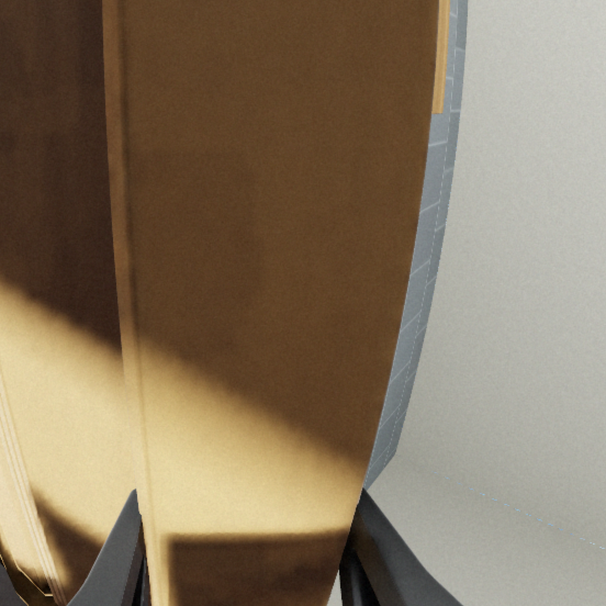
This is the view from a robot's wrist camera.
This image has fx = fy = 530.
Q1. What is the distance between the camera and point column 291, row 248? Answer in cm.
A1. It's about 7.8cm away.

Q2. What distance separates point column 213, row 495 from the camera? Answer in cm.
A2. About 9.7cm from the camera.

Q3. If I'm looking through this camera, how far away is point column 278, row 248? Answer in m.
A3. It's roughly 0.077m from the lens.

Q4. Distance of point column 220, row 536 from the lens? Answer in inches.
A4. Somewhere near 4.1in.

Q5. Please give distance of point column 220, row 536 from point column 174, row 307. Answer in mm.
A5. Best guess: 54mm.

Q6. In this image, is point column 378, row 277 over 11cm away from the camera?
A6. No

